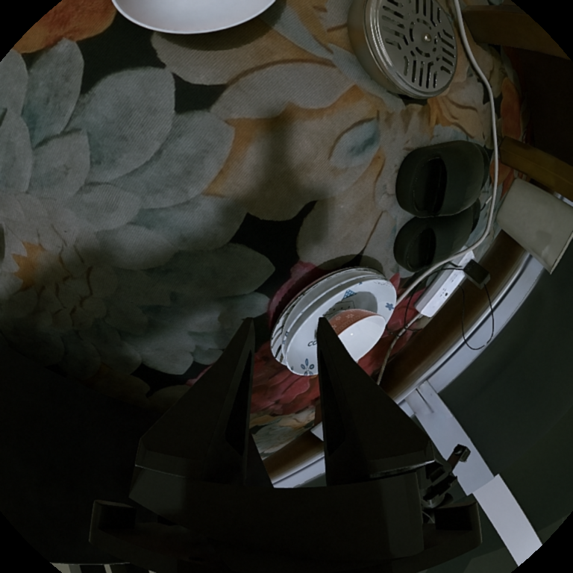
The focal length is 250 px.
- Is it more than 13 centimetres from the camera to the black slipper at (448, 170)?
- Yes
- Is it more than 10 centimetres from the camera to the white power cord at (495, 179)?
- Yes
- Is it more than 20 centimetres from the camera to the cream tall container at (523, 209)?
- Yes
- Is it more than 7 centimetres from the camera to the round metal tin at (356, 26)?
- Yes
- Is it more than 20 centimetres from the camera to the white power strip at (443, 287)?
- Yes
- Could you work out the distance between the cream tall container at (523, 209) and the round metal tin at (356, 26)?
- 55.4 centimetres
